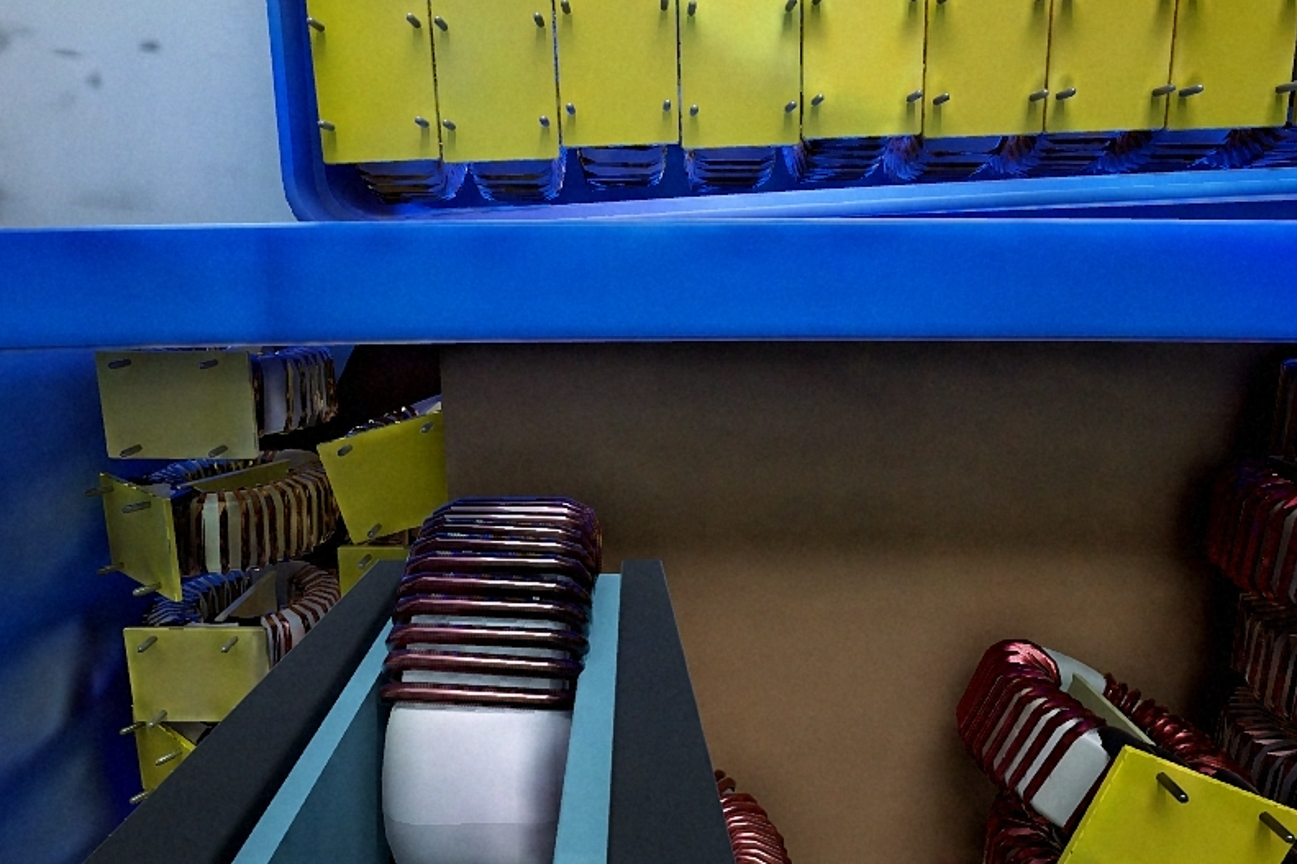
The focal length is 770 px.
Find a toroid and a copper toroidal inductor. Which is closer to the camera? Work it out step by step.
Toroid: at (727, 13), depth: about 11.3 cm
Copper toroidal inductor: at (1145, 797), depth: about 9.2 cm
Compare the depths: 9.2 < 11.3
Closer to the camera: copper toroidal inductor
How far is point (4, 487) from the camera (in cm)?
11.7
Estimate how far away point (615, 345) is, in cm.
11.3
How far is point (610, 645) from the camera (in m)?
0.065
